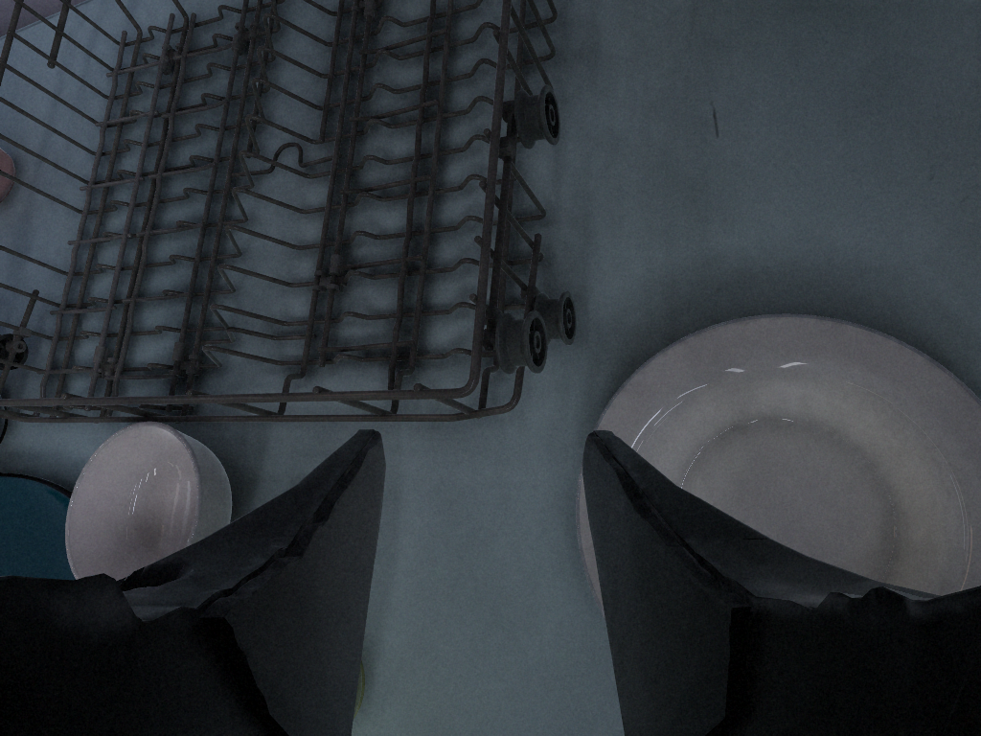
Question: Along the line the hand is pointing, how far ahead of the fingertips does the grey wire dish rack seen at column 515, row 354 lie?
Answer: approximately 11.2 cm

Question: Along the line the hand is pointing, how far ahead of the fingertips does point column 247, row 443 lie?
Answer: approximately 16.7 cm

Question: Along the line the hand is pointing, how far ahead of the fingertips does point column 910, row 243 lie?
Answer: approximately 17.3 cm

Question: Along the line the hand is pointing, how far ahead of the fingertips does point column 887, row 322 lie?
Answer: approximately 13.9 cm

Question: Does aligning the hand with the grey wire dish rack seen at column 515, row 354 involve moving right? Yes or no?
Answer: yes

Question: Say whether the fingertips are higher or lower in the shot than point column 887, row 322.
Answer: lower

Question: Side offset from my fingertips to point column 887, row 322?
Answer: right: 19.8 cm

